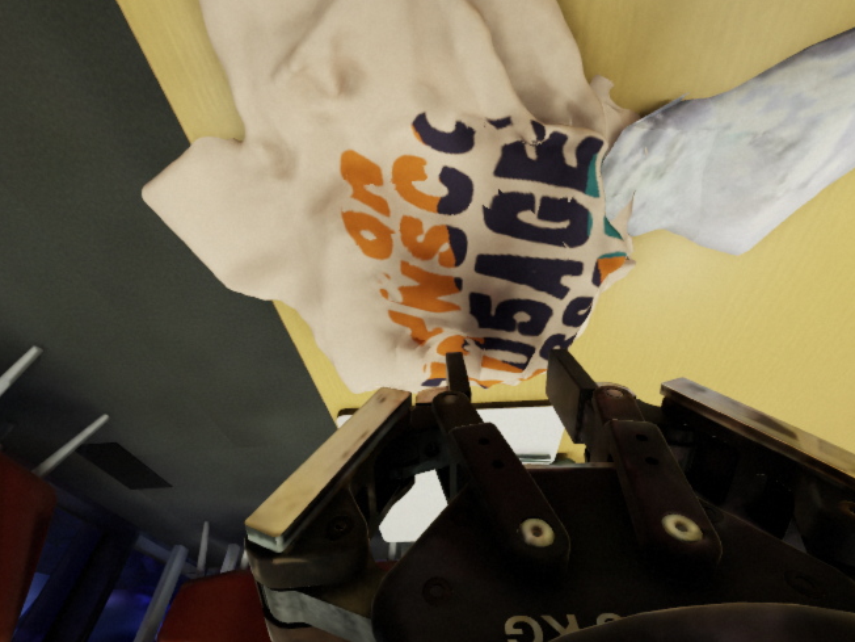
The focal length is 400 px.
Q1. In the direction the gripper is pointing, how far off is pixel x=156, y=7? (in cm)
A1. About 3.8 centimeters.

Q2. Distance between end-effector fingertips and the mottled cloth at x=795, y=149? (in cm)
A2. About 16.0 centimeters.

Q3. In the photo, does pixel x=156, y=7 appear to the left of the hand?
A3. Yes.

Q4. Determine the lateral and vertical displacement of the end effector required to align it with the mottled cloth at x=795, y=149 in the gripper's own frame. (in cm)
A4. 12.7 centimeters to the right and 8.9 centimeters up.

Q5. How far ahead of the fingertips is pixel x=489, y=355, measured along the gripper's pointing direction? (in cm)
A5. About 0.8 centimeters.

